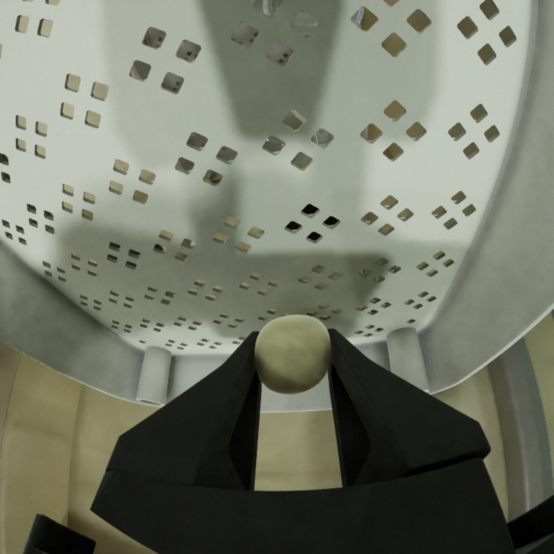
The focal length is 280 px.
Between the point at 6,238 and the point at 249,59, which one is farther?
the point at 6,238

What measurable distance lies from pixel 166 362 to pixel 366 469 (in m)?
0.147

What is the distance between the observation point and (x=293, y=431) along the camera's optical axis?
0.789 feet

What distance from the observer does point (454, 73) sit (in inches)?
1.62

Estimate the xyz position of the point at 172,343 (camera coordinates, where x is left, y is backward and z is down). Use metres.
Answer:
(0.064, -0.163, 0.041)

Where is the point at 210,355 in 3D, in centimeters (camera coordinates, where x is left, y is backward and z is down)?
(4.4, -17.6, 5.2)

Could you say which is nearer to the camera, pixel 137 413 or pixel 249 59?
pixel 249 59

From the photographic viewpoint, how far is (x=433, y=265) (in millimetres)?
97

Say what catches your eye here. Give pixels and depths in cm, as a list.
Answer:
- cream soap bar (302, 366): 8.3 cm

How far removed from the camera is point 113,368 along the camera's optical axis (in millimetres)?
152

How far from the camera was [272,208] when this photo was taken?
77 mm

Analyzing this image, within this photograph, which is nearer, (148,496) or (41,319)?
(148,496)

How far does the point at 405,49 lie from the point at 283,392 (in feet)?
0.320

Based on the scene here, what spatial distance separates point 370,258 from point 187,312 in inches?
3.37

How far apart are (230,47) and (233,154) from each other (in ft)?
0.968

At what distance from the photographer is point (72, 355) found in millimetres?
122

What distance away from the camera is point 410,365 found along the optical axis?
130 mm

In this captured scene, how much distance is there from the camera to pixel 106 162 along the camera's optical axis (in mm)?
61
